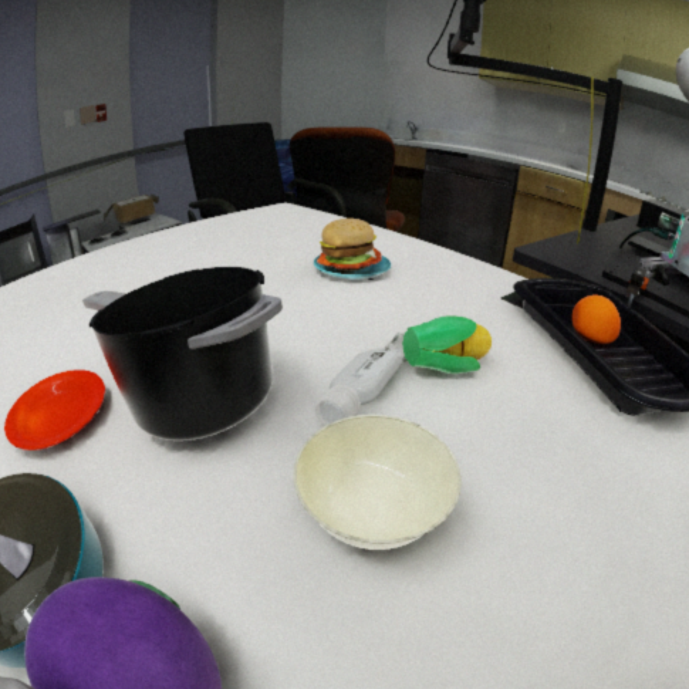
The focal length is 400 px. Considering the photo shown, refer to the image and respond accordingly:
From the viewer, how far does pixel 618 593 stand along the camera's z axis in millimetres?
149

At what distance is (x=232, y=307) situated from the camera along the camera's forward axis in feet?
0.696

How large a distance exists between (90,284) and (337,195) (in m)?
1.293

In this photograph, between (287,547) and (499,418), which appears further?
(499,418)

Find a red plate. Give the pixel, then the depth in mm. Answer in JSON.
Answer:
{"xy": [54, 414], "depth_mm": 261}

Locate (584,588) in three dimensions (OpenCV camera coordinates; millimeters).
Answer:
(126, 126, 155)

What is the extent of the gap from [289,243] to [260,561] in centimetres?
51.3

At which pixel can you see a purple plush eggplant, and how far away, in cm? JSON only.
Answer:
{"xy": [94, 676], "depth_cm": 7.4}

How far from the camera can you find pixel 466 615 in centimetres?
15.1

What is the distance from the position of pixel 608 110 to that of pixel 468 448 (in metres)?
0.853

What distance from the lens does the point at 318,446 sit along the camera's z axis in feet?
0.691

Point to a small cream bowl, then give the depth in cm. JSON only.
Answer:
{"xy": [350, 453], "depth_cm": 22.3}

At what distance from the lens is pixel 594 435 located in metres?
0.256

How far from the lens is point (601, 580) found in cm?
15.7

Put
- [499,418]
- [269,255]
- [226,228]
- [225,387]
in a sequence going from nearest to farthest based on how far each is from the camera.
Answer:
[225,387] → [499,418] → [269,255] → [226,228]

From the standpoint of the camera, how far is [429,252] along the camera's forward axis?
596mm

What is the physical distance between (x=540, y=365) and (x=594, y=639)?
24.7cm

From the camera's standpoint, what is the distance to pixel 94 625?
88 millimetres

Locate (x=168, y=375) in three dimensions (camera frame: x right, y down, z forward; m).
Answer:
(-0.096, 0.016, 0.204)

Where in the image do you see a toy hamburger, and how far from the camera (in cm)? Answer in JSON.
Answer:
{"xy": [340, 249], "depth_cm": 47.4}

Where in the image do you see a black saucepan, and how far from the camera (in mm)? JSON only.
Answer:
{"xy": [199, 343], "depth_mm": 200}

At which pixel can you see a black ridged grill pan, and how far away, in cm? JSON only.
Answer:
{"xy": [641, 368], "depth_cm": 33.2}

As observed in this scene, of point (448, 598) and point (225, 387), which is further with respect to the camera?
point (225, 387)
